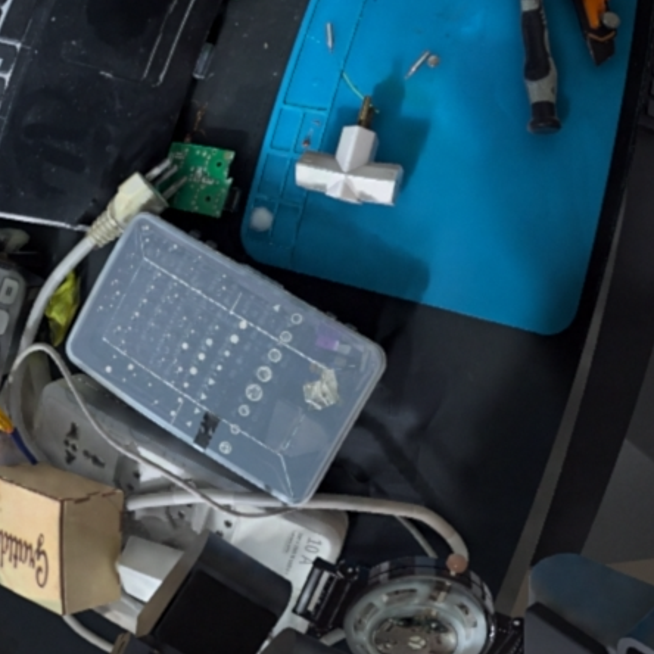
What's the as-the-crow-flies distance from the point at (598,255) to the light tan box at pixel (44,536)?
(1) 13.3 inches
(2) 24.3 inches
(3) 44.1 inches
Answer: 1
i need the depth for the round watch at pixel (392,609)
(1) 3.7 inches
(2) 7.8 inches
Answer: 1
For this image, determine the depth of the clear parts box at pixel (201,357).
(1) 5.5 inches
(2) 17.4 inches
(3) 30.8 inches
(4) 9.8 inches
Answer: 4
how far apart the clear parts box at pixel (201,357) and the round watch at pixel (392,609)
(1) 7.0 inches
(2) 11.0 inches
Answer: 1
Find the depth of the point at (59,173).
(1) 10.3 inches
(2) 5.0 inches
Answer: 1
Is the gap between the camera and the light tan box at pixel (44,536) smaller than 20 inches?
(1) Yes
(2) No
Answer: 1
